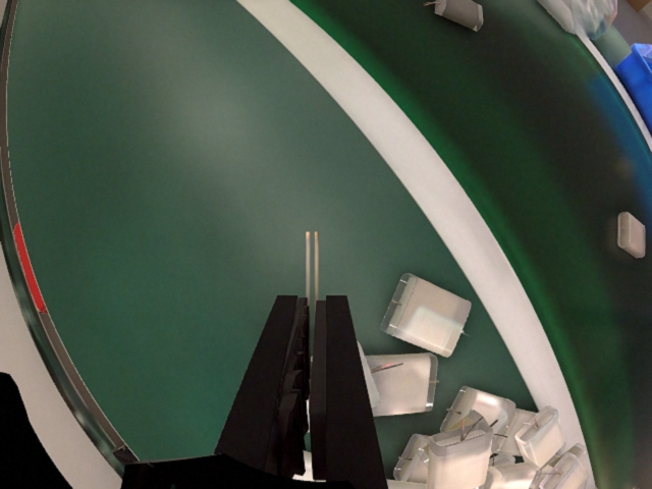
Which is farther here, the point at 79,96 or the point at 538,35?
the point at 538,35

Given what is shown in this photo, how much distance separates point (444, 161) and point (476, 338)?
0.138 m

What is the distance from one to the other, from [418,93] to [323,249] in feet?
0.502

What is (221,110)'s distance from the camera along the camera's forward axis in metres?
0.202

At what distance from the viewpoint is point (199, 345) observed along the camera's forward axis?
0.596 ft

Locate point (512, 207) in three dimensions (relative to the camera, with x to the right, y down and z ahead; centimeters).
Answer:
(15.6, -3.1, 21.1)

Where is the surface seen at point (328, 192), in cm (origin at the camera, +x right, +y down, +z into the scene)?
(0.2, -3.6, 20.0)

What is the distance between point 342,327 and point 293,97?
0.193 metres

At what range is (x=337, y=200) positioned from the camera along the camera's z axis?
200mm

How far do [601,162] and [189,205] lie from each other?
0.429 meters

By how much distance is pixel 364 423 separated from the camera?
0.137 ft

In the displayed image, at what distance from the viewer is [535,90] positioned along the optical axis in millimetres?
232

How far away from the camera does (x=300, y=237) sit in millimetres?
195

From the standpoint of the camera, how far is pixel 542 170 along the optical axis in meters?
0.219

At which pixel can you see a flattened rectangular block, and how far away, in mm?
(631,231), 204 mm

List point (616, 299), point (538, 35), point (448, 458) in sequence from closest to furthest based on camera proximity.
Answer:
point (448, 458) < point (616, 299) < point (538, 35)

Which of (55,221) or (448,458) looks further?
(55,221)

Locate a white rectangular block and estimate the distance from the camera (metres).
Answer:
(426,307), 0.177 metres

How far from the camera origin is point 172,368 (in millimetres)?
178
